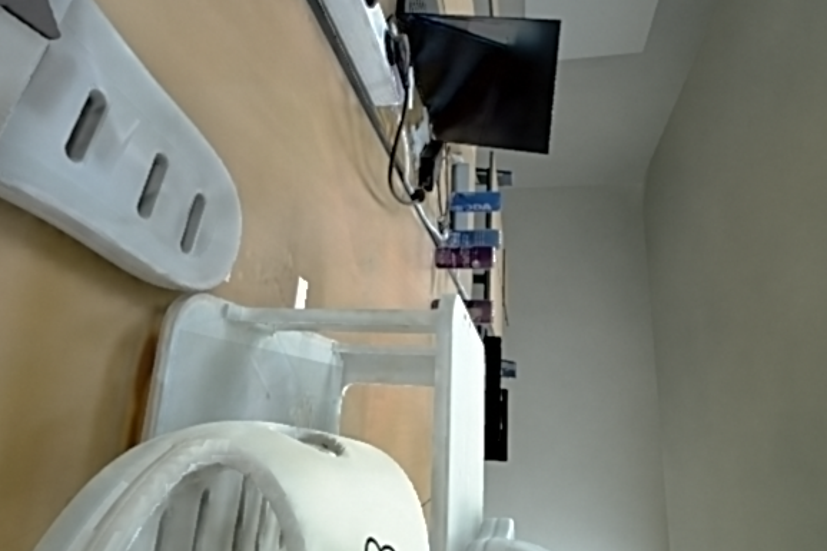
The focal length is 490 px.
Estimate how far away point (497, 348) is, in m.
2.033
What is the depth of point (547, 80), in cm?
78.8
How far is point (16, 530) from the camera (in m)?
0.196
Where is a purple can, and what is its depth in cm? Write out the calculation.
Pixel: (468, 258)
Edge pixels: (433, 256), (494, 256)
Apparent size = 494 - 433 = 61 px
Actual size ≈ 13.3 cm
Depth = focal length * actual size / apparent size = 490 * 13.3 / 61 = 106.8 cm
